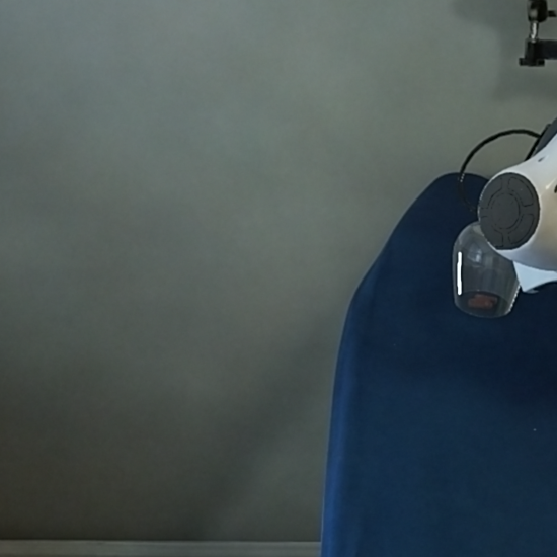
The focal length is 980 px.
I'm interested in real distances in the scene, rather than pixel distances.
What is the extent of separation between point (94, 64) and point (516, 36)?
666mm

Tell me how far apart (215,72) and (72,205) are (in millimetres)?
342

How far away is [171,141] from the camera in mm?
1618

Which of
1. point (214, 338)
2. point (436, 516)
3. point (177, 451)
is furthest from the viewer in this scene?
point (177, 451)

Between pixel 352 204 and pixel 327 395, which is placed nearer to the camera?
pixel 352 204

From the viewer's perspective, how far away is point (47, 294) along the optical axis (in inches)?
69.44

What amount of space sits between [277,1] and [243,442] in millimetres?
841

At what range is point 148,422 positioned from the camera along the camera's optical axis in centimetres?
188.4

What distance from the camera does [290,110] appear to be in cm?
158.3

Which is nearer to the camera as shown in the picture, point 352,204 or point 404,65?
point 404,65

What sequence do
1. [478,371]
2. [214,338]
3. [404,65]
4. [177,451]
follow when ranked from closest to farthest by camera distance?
[478,371], [404,65], [214,338], [177,451]

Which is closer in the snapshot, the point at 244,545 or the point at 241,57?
the point at 241,57

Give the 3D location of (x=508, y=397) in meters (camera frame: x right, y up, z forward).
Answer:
(0.249, -0.129, 1.041)

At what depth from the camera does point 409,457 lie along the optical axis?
948 millimetres

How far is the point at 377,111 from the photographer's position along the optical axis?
157.5 cm

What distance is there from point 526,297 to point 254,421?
77.1 cm

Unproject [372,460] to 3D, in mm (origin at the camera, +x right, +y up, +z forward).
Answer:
(91, -177, 944)

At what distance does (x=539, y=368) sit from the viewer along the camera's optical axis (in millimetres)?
1093

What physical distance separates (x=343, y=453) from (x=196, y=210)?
31.48 inches

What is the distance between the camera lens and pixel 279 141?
1608 mm

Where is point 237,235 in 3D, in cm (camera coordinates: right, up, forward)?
(-7.0, 7.4, 169.1)

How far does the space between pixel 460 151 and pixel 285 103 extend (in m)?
0.30

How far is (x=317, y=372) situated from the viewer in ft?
5.94
